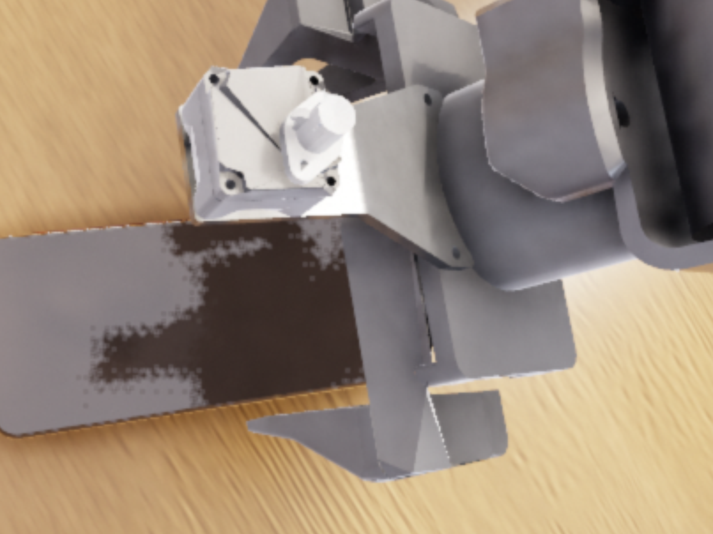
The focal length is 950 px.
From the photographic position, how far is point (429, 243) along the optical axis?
227mm

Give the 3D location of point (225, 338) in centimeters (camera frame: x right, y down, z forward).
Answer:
(-5.0, 2.8, 36.3)

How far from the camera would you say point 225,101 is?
180mm

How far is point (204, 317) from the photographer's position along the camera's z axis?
362 millimetres

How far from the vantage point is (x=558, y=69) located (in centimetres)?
21.5

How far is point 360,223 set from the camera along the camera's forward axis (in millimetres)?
248

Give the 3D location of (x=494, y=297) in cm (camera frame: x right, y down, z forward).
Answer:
(3.6, 0.8, 25.1)

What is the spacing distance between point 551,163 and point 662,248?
3.0 cm

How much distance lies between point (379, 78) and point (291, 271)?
0.319ft

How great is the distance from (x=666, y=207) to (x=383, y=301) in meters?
0.072

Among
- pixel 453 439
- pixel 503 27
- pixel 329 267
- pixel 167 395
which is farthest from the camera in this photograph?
pixel 329 267

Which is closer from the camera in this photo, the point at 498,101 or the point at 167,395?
the point at 498,101

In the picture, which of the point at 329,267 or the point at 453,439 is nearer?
the point at 453,439

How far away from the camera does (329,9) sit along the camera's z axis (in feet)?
0.906

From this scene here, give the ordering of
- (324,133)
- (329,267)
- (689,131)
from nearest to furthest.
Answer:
(324,133) → (689,131) → (329,267)

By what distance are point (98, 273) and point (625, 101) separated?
0.693 feet

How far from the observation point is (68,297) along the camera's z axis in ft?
1.139

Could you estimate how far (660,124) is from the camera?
23.2 cm

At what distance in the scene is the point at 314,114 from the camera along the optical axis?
0.571 feet

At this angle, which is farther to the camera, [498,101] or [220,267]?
[220,267]

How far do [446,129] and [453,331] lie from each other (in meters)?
0.051

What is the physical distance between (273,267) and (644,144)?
186mm

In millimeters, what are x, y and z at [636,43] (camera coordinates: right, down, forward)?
(67, -53, 232)
